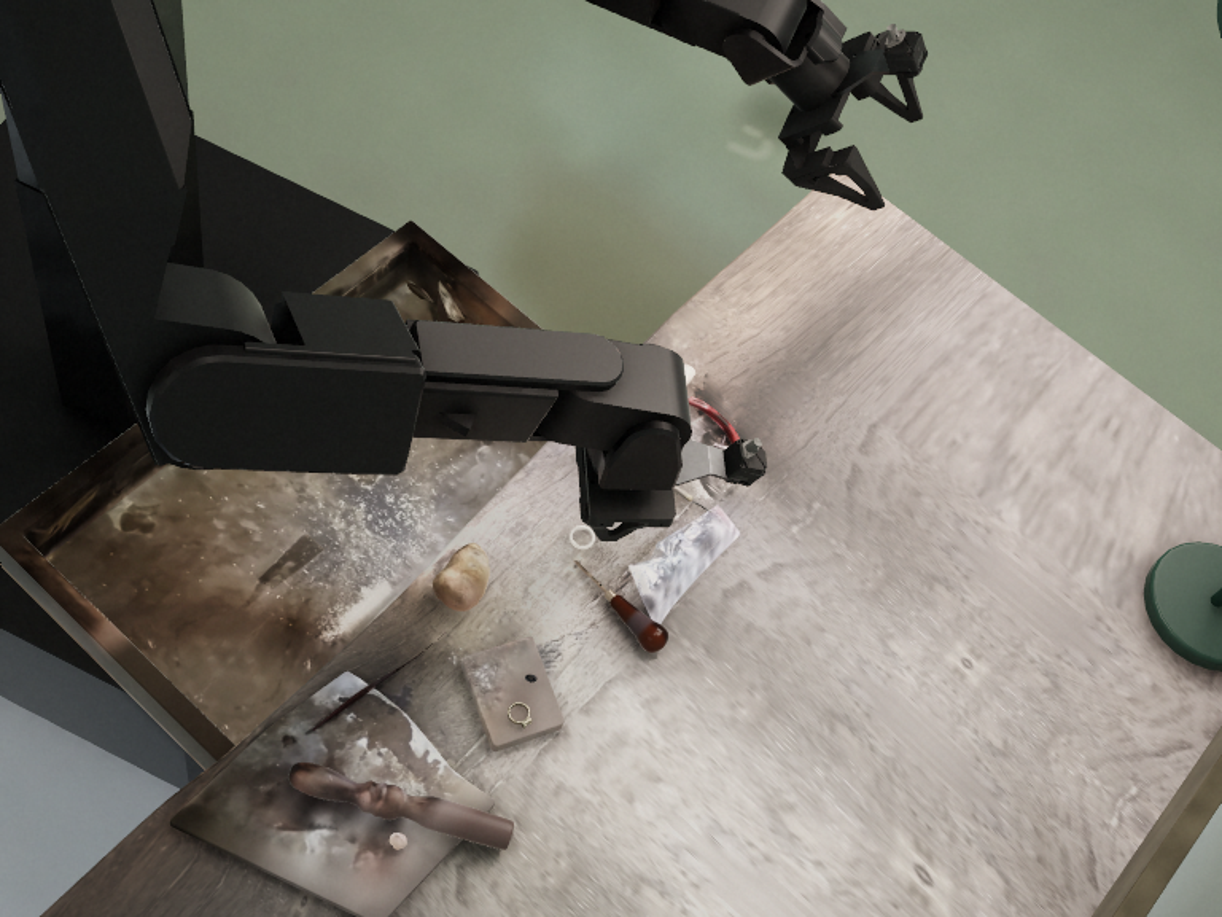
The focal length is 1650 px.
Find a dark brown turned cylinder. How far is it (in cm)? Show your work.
Position in the image: (467, 830)
Endpoints: (288, 773), (513, 837)
Size in pixels = √((513 − 288)² + (837 − 773)²) = 234 px
Real size ≈ 17.2 cm
Depth = focal length × real size ÷ size in pixels = 1650 × 17.2 ÷ 234 = 121.3 cm
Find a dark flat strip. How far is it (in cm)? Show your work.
Position in the image: (295, 556)
Endpoints: (268, 585), (315, 541)
Size in pixels = √((315 − 268)² + (585 − 541)²) = 64 px
Real size ≈ 5.7 cm
Depth = focal length × real size ÷ size in pixels = 1650 × 5.7 ÷ 64 = 147.0 cm
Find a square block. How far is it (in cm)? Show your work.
Position in the image: (505, 661)
Endpoints: (496, 646), (529, 739)
Size in pixels = √((529 − 496)² + (739 − 646)²) = 99 px
Real size ≈ 8.0 cm
Depth = focal length × real size ÷ size in pixels = 1650 × 8.0 ÷ 99 = 133.3 cm
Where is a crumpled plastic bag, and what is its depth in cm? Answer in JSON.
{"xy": [670, 562], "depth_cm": 137.8}
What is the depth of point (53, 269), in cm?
145.8
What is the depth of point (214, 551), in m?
1.435
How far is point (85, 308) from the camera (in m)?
1.487
